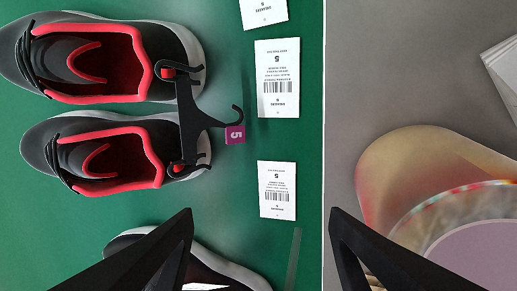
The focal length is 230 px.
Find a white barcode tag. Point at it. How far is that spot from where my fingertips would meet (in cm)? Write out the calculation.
Where the fingertips would meet: at (261, 217), depth ≈ 11.2 cm
White barcode tag: at (279, 204), depth ≈ 29.0 cm
Ahead = object depth − fingertip depth = 29.0 − 11.2 = 17.8 cm
Right of the fingertips ≈ 2.5 cm
Down from the fingertips ≈ 3.9 cm
Distance = √(ahead² + right² + down²) = √(17.8² + 2.5² + 3.9²) = 18.4 cm
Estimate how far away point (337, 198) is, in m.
0.251
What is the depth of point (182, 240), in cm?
9.7
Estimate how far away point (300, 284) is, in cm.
32.7
